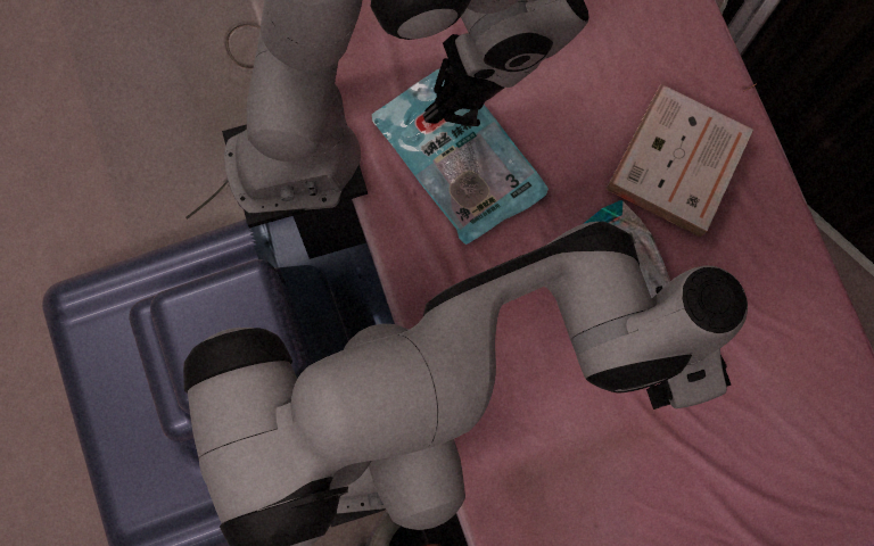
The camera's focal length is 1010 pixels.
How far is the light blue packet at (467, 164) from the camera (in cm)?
174.7
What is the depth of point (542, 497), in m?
1.57
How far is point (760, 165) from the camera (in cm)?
171.7
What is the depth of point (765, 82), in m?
2.17
